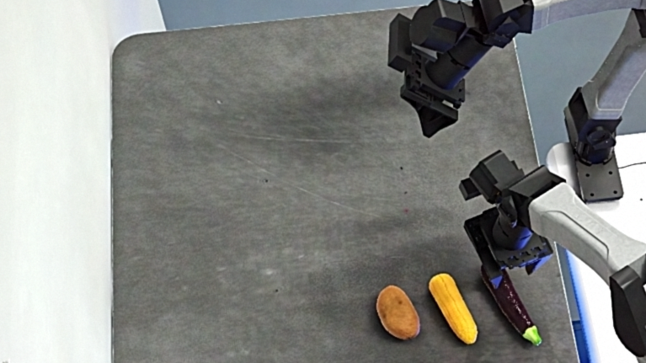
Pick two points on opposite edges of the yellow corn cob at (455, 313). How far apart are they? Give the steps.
Real span: about 12.8 cm
Edge pixels: (436, 275), (470, 343)
Apparent span = sqrt((470 - 436)^2 + (343 - 275)^2) = 76 px
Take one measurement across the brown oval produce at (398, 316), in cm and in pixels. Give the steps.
Real span: about 9.2 cm
Edge pixels: (384, 289), (409, 338)
Apparent span = sqrt((409 - 384)^2 + (338 - 289)^2) = 55 px
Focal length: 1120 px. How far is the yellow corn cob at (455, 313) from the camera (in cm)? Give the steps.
Depth = focal length * real span / apparent span = 1120 * 12.8 / 76 = 188.6 cm
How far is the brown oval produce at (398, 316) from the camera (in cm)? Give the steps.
Depth = focal length * real span / apparent span = 1120 * 9.2 / 55 = 187.3 cm
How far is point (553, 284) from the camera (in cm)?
187.9
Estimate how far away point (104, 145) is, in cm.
198.6
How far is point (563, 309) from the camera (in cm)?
185.8
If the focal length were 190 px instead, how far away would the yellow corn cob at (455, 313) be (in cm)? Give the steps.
Depth = focal length * real span / apparent span = 190 * 12.8 / 76 = 32.0 cm
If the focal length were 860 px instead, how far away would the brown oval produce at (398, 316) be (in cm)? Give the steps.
Depth = focal length * real span / apparent span = 860 * 9.2 / 55 = 143.9 cm
